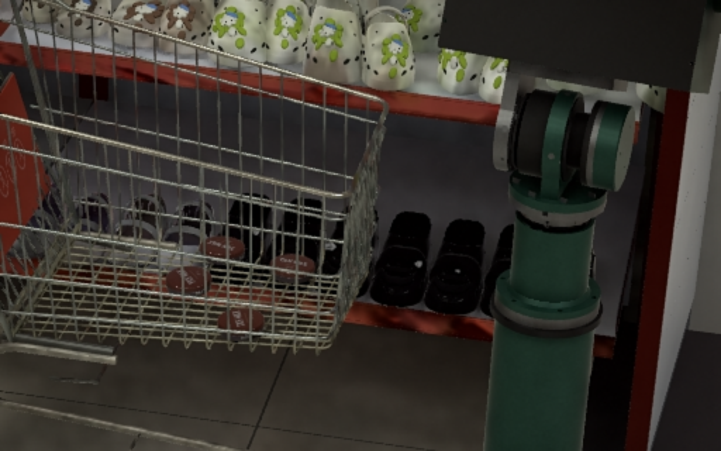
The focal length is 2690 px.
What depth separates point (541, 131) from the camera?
3308 millimetres

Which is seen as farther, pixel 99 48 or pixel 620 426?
pixel 620 426

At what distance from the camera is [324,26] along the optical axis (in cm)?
392.4

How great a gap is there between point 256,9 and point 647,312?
0.73 m

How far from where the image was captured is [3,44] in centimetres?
401.8

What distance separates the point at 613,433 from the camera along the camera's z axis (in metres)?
4.38

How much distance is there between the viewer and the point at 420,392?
15.024ft

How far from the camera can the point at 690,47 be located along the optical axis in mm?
3223

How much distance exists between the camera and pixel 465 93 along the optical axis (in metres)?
3.93

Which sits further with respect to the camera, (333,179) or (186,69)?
(333,179)

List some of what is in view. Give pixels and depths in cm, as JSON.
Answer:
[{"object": "wire basket trolley", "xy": [26, 168], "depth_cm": 390.3}, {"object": "black school shoe", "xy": [447, 274], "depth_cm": 409.6}, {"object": "white clog", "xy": [396, 57], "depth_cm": 392.3}]

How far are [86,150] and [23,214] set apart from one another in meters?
0.66

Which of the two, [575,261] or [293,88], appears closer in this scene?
[575,261]

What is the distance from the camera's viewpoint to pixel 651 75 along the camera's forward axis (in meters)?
3.24

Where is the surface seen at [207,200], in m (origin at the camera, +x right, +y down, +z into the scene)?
(-0.248, -0.040, 4.368)

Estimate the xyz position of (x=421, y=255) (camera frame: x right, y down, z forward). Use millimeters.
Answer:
(94, 46, 4126)

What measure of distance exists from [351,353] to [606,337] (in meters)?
0.76

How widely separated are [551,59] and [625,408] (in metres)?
1.31
